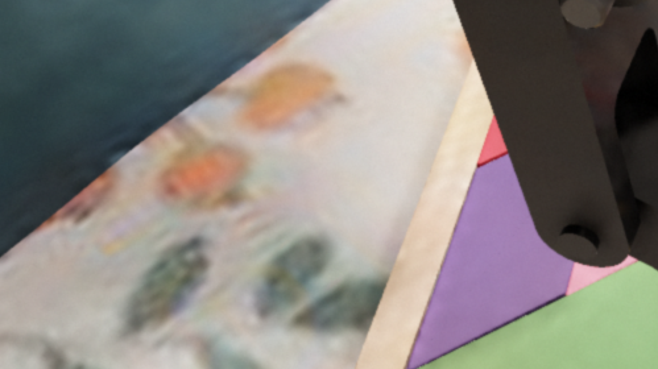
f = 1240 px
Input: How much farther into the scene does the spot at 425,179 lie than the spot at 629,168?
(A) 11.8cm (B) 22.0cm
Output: A
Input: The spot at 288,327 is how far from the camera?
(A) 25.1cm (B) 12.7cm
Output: A
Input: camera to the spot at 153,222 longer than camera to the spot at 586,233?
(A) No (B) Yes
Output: B
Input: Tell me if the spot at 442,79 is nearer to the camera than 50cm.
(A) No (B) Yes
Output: B
